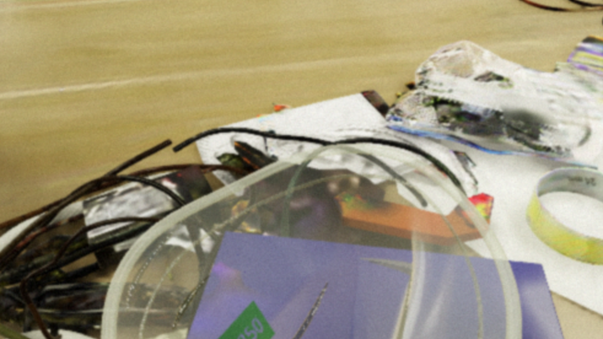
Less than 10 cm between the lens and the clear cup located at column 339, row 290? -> No
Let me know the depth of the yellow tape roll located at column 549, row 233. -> About 35.6 cm
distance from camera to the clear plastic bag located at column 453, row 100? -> About 46.2 cm
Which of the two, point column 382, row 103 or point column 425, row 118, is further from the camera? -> Point column 382, row 103
